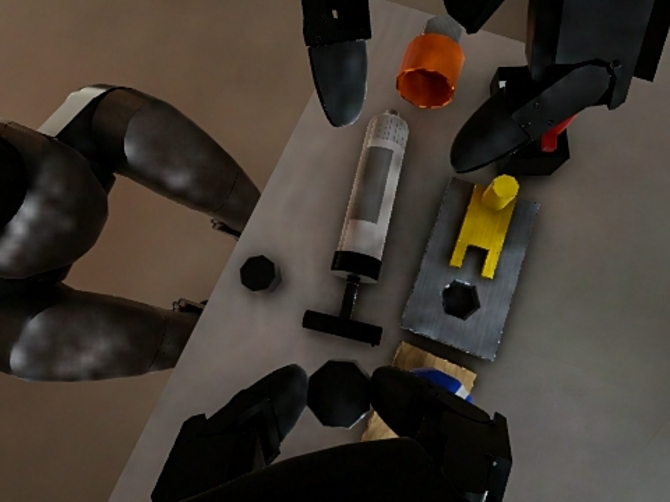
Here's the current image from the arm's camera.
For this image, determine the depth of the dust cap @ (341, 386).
roughly 16.4 centimeters
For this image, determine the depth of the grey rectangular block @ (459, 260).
roughly 27.6 centimeters
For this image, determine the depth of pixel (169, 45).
roughly 129.0 centimeters
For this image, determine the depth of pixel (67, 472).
roughly 101.3 centimeters
